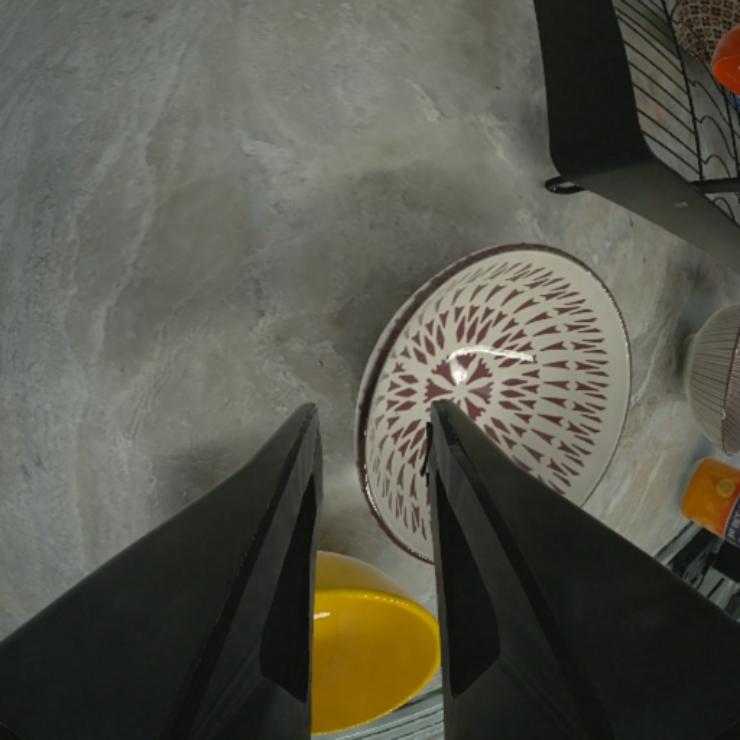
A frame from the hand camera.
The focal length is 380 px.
Where does the black dish rack at (591, 39) sit laterally compared with the fingertips? (Unit: inches) No need to be exact. Count right as positive. 4
Looking at the gripper, is point (272, 392) off to its left or its right? left
How far should I advance the hand so its fingertips are level with the black dish rack at (591, 39)? (Unit: inches) No need to be exact. 4
teleop check: sideways distance from claw to point (67, 412)? (Unit: inches) No need to be exact. Use signs: + is right. -5
side-to-side offset of point (96, 237) from fingertips
(Unit: inches) No need to be exact. Count right as positive. -4
Along the gripper's pointing direction, how far is the fingertip plane from point (272, 392)? (Unit: inches) No need to be exact. 2
